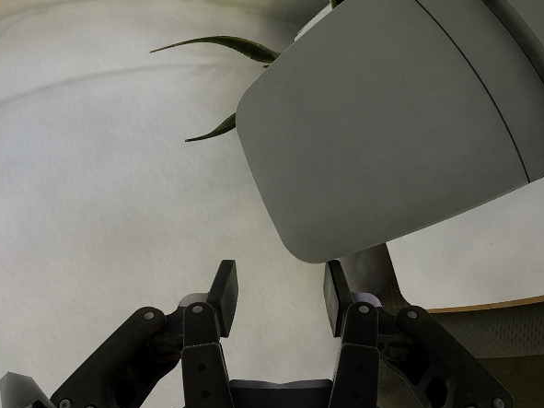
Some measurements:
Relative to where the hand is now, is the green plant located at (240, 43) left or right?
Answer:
It's left for the green plant located at (240, 43).
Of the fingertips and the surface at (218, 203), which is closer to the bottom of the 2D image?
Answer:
The fingertips are closer to the bottom edge than the surface at (218, 203).
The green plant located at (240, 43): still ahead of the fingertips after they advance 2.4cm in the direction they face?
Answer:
Yep.
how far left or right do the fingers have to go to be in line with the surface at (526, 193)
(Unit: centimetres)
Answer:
Close to 34.3cm to the right.
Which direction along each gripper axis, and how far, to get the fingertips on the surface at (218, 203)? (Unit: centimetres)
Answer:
Shift 12.2cm to the left, 6.4cm down and 34.0cm forward.
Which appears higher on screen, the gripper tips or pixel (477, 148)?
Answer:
Pixel (477, 148) is higher in the image.
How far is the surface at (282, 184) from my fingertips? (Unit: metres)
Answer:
roughly 0.048m
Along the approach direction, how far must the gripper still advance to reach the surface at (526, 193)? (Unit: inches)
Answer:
About 4.4in.
